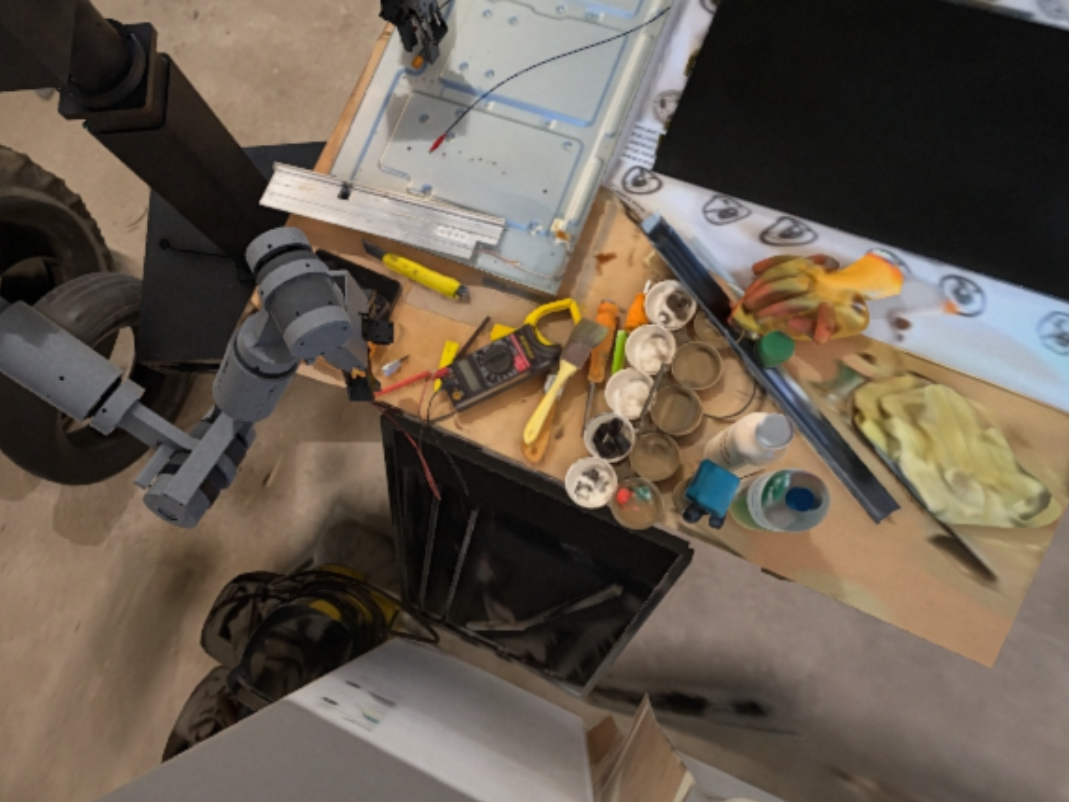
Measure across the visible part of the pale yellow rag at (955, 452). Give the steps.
True size ≈ 13.3 cm
Edges: (909, 492), (985, 427)
Apparent size = √((985 - 909)² + (492 - 427)²) = 100 px
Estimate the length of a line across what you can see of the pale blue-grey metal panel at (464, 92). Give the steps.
True size ≈ 42.8 cm
Edges: (380, 59), (613, 152)
Apparent size = √((613 - 380)² + (152 - 59)²) = 251 px
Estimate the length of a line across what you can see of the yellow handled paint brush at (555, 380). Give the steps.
True size ≈ 19.0 cm
Edges: (526, 425), (596, 321)
Apparent size = √((596 - 526)² + (425 - 321)²) = 125 px
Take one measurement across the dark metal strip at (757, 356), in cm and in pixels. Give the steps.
True size ≈ 54.7 cm
Edges: (645, 218), (887, 516)
Apparent size = √((887 - 645)² + (516 - 218)²) = 384 px
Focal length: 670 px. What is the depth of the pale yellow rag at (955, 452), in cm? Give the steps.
Depth = focal length · true size / apparent size = 670 · 13.3 / 100 = 89.1 cm
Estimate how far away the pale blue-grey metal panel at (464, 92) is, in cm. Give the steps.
Depth = focal length · true size / apparent size = 670 · 42.8 / 251 = 114.2 cm
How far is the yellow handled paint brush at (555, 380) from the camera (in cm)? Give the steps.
Depth = focal length · true size / apparent size = 670 · 19.0 / 125 = 101.8 cm
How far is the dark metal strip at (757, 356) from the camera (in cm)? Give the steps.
Depth = focal length · true size / apparent size = 670 · 54.7 / 384 = 95.4 cm
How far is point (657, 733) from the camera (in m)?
1.170
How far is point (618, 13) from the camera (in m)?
1.094
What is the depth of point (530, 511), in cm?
126.8
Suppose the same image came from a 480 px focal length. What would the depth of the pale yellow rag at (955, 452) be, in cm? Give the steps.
Depth = focal length · true size / apparent size = 480 · 13.3 / 100 = 63.8 cm
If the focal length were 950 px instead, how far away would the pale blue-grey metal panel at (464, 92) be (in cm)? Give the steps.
Depth = focal length · true size / apparent size = 950 · 42.8 / 251 = 162.0 cm
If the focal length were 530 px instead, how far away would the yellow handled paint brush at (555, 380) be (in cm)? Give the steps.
Depth = focal length · true size / apparent size = 530 · 19.0 / 125 = 80.6 cm
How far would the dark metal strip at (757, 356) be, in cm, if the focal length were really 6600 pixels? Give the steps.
Depth = focal length · true size / apparent size = 6600 · 54.7 / 384 = 940.2 cm
